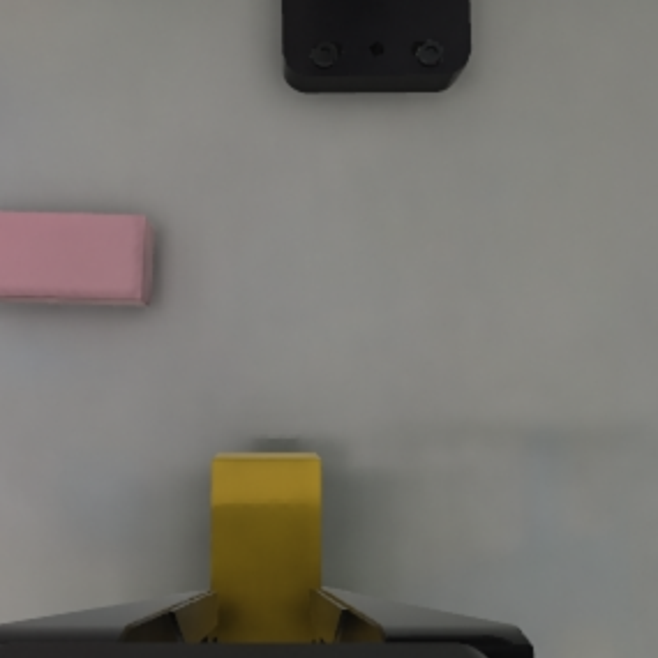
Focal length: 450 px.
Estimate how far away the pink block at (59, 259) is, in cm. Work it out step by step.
True size ≈ 3.2 cm
Edges: (59, 302), (61, 212)
Size in pixels = √((61 - 59)² + (302 - 212)²) = 90 px
Depth = focal length · true size / size in pixels = 450 · 3.2 / 90 = 16.0 cm
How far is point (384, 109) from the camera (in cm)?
17.4
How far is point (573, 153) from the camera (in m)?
0.17
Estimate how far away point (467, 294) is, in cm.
17.1
